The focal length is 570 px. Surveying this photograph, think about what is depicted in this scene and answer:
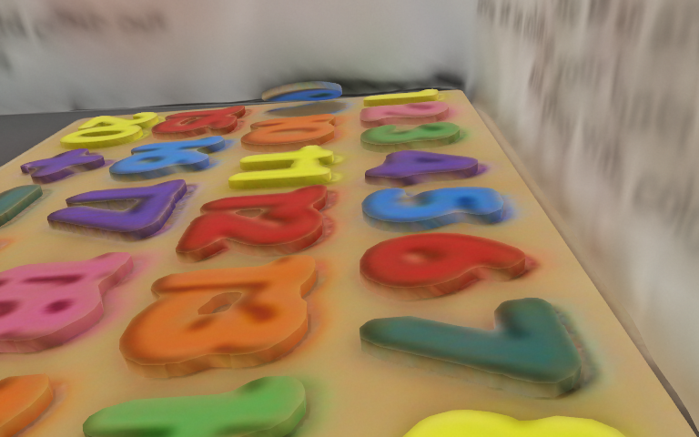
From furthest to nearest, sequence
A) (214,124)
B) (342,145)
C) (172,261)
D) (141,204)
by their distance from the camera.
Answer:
(214,124)
(342,145)
(141,204)
(172,261)

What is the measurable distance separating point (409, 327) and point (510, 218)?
0.068 meters

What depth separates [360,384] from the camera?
0.115 meters

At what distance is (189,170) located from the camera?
0.783 feet

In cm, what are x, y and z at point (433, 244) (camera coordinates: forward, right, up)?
(15.8, 2.3, -0.7)

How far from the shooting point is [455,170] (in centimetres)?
20.7

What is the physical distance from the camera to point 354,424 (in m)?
0.106

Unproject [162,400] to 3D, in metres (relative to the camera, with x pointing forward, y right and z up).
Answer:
(0.111, -0.036, -0.035)

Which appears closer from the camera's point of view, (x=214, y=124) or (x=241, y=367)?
(x=241, y=367)

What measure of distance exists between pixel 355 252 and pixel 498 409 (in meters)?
0.069

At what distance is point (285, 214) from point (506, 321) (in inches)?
3.35

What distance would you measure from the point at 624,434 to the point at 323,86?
9.35 inches

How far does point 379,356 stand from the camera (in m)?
0.121

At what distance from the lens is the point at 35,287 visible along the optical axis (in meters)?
0.155

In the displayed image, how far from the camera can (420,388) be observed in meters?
0.113

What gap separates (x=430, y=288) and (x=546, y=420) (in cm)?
4.7

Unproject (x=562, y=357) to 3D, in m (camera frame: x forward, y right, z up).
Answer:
(0.112, 0.042, -0.027)

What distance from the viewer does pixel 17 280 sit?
159 mm

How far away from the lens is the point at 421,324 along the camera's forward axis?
4.94 inches

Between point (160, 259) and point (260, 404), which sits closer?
point (260, 404)

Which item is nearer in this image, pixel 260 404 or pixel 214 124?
pixel 260 404

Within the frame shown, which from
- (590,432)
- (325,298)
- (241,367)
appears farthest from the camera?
(325,298)
